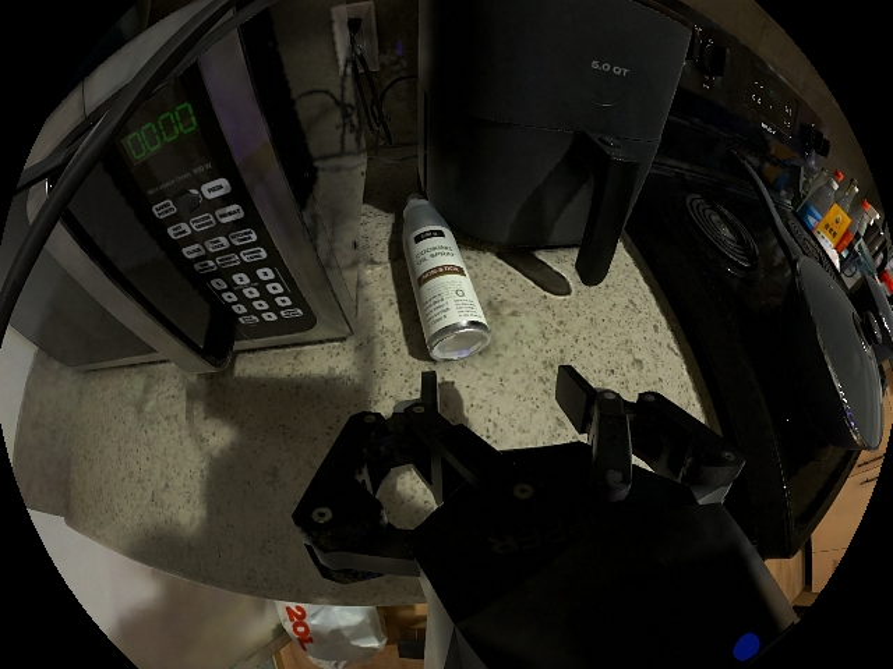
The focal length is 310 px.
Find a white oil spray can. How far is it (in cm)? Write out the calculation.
Pixel: (438, 280)
Edge pixels: (413, 287), (467, 271)
Size in the image = √((467 - 413)² + (287 - 271)²) = 56 px
Physical size ≈ 4.9 cm
Distance from the camera = focal length × physical size / size in the image = 310 × 4.9 / 56 = 27.1 cm
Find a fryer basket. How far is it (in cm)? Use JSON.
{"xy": [479, 159], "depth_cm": 24.3}
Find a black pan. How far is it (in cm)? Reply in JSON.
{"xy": [796, 329], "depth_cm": 18.0}
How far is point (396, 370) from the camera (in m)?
0.271
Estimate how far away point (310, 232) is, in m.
0.161
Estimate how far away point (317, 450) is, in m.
0.234
